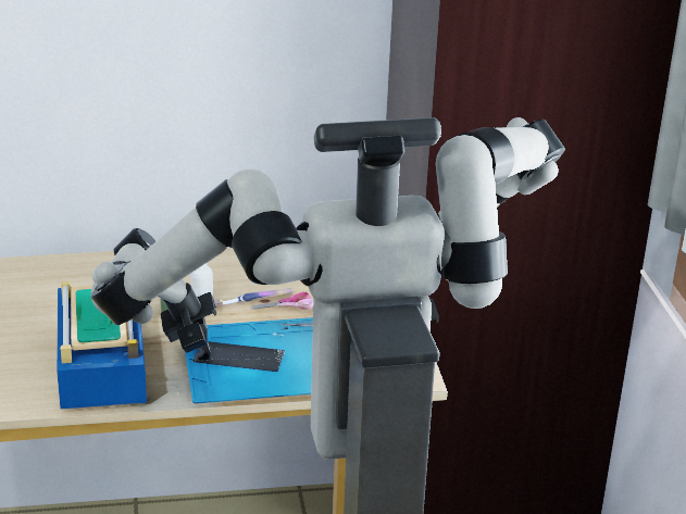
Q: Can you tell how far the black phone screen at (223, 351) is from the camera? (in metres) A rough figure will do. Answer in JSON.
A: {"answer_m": 2.5}
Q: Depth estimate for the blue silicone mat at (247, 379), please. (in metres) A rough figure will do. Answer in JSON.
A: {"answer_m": 2.4}
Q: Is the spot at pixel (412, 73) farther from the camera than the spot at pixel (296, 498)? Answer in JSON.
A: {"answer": false}
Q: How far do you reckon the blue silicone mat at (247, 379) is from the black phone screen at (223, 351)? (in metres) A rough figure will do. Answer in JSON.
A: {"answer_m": 0.1}
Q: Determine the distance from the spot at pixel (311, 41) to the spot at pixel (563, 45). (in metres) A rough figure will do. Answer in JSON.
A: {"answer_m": 0.6}
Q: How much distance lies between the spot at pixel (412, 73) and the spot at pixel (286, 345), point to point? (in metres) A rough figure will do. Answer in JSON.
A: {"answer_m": 0.6}
